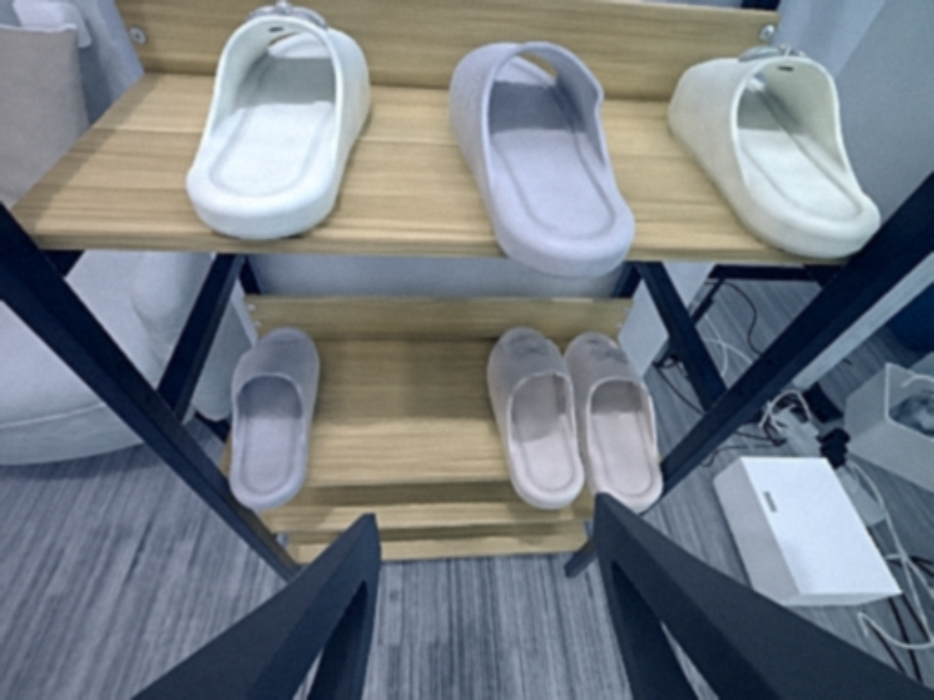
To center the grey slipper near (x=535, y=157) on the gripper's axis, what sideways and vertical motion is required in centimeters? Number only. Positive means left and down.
(-4.4, -8.5)
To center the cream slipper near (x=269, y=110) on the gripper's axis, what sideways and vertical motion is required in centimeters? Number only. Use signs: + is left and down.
(+15.3, -11.7)
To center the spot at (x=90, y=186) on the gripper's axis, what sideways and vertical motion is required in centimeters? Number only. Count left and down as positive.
(+25.8, -6.7)
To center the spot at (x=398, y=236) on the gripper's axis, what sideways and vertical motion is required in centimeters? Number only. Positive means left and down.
(+5.0, -3.7)
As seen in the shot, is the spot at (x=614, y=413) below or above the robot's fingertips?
above
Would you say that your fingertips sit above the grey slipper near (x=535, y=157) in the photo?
no
